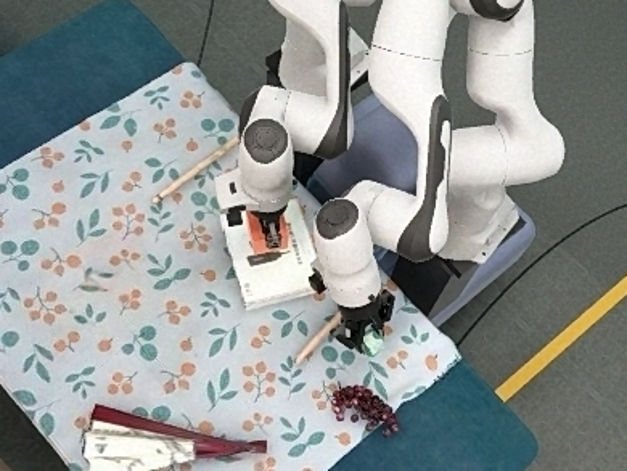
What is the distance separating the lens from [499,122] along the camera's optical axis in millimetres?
1391

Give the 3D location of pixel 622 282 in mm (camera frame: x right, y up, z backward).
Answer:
(1030, -152, -2515)

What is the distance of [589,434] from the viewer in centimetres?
230.2

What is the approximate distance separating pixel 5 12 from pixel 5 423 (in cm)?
136.6

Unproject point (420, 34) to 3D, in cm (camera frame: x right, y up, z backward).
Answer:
(15.8, 29.1, -116.1)

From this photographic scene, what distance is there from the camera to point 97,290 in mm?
1639

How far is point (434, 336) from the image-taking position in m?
1.630

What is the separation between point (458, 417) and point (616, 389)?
104.3cm

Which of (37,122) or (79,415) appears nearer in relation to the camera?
(79,415)

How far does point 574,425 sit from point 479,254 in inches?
37.07

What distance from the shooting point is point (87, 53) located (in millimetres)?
1863

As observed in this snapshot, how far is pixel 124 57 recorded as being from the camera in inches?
73.43

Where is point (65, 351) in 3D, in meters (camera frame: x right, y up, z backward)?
(-0.476, -0.228, -1.585)

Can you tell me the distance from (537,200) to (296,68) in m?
1.195

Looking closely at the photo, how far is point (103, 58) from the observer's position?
1860 millimetres

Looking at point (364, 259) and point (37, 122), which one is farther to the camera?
point (37, 122)

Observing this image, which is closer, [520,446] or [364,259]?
[364,259]

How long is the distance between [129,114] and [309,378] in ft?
2.315

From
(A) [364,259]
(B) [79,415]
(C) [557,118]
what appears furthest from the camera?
(C) [557,118]

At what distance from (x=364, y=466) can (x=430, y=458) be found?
0.438ft

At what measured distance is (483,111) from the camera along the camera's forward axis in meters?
2.752

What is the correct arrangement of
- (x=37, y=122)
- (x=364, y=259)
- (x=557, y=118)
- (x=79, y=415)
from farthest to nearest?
(x=557, y=118)
(x=37, y=122)
(x=79, y=415)
(x=364, y=259)

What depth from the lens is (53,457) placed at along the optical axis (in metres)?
2.219
